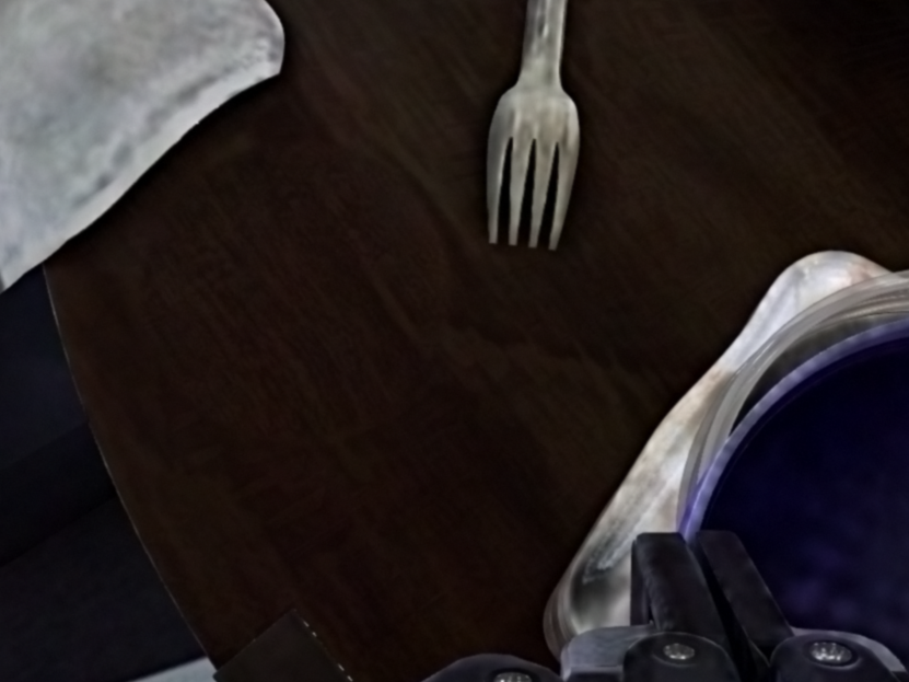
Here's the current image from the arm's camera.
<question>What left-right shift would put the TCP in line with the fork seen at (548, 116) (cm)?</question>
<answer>left 0.9 cm</answer>
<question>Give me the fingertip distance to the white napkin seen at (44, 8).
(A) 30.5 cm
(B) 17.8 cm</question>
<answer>(A)</answer>
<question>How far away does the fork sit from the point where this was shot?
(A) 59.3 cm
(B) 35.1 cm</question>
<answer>(B)</answer>
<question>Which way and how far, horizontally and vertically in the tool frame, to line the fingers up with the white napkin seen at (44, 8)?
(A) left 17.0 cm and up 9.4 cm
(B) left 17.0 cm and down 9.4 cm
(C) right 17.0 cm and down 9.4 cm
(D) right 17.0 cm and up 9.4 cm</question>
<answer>(A)</answer>
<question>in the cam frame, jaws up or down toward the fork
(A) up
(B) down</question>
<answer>(A)</answer>
